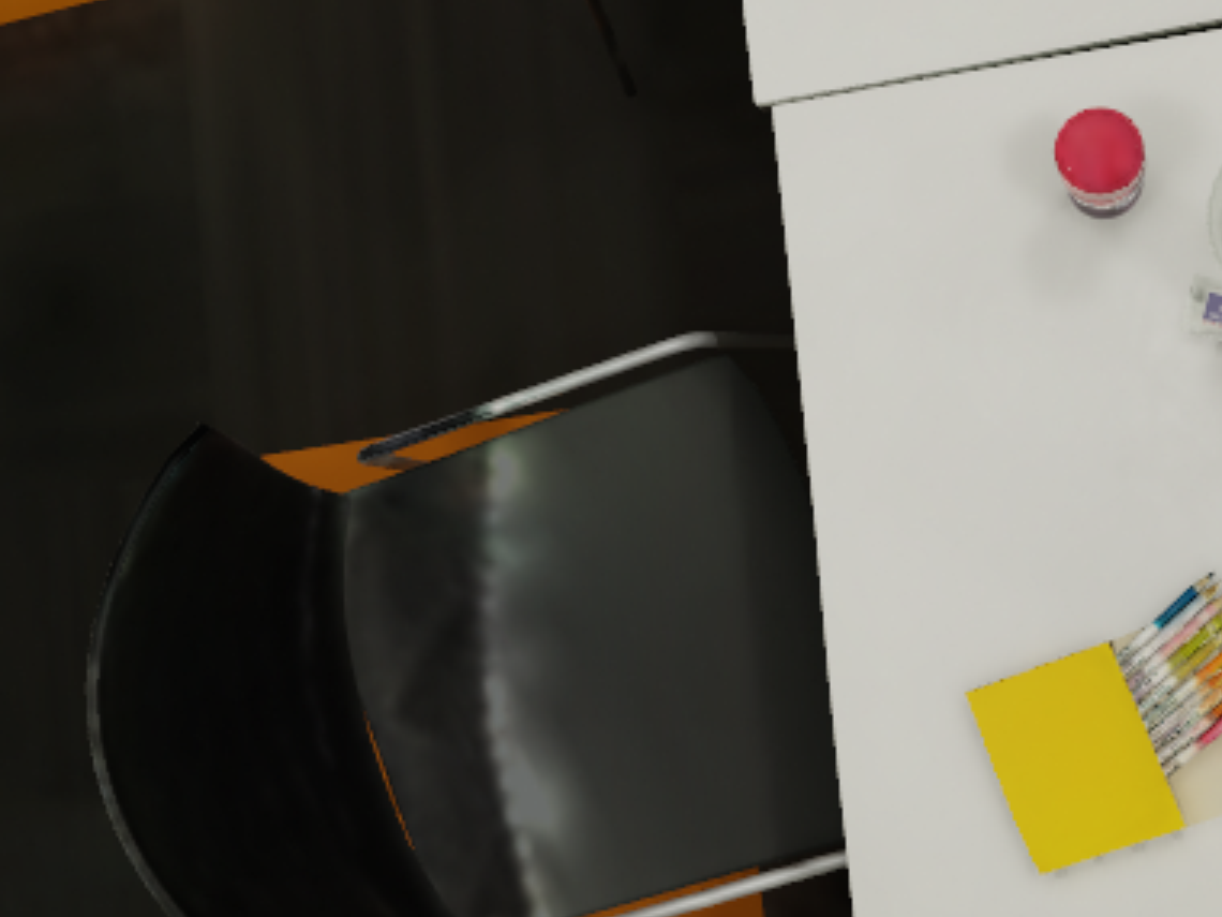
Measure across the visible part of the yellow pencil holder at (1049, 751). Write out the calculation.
Real size ~ 12.0 cm
Edge pixels: (1110, 640), (1177, 830)
Apparent size = sqrt((1177 - 1110)**2 + (830 - 640)**2) = 201 px
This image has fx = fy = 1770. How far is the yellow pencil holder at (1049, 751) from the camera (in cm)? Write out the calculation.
Distance from the camera = focal length * real size / apparent size = 1770 * 12.0 / 201 = 105.7 cm
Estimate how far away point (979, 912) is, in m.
1.138
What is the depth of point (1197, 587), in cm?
110.7
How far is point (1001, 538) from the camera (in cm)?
115.4
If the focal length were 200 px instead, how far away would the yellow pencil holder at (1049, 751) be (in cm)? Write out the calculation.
Distance from the camera = focal length * real size / apparent size = 200 * 12.0 / 201 = 11.9 cm
